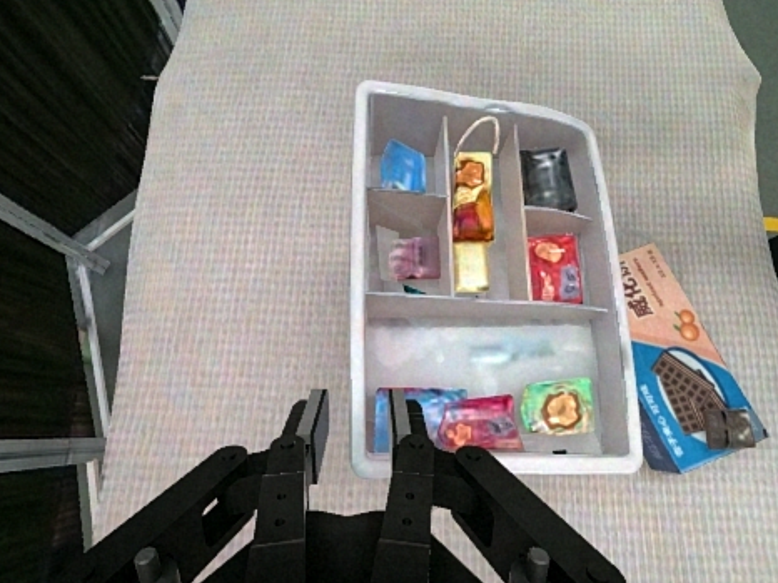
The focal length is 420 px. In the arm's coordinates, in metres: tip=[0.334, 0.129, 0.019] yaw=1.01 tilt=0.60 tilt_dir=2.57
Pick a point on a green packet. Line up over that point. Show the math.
Green packet: pixel (558, 406)
Spot straight below the gripper: (358, 415)
Gap right in the picture ≈ 0.112 m
Gap up in the picture ≈ 0.006 m
Picture right, in the arm's axes = (cos(yaw), sin(yaw)) = (cos(1.01), sin(1.01)) = (0.532, 0.847)
Picture up, in the arm's axes = (-sin(yaw), cos(yaw)) = (-0.847, 0.532)
Move = gap right × picture right + gap up × picture up = 0.112 × (0.532, 0.847) + 0.006 × (-0.847, 0.532) = (0.055, 0.098) m
Goal = tip + move = (0.334, 0.129) + (0.055, 0.098) = (0.389, 0.227) m
Distance to move = √(0.055² + 0.098²) = 0.112 m
Already lined up (within 0.02 m)? 0.112 ≥ 0.02, so no
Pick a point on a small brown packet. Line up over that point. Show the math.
Small brown packet: pixel (758, 436)
Spot straight below the gripper: (358, 415)
Gap right in the picture ≈ 0.359 m
Gap up in the picture ≈ -0.013 m
Picture right, in the arm's axes = (cos(yaw), sin(yaw)) = (cos(1.01), sin(1.01)) = (0.532, 0.847)
Picture up, in the arm's axes = (-sin(yaw), cos(yaw)) = (-0.847, 0.532)
Move = gap right × picture right + gap up × picture up = 0.359 × (0.532, 0.847) + (-0.013) × (-0.847, 0.532) = (0.202, 0.297) m
Goal = tip + move = (0.334, 0.129) + (0.202, 0.297) = (0.536, 0.426) m
Distance to move = √(0.202² + 0.297²) = 0.359 m
Already lined up (within 0.02 m)? 0.359 ≥ 0.02, so no
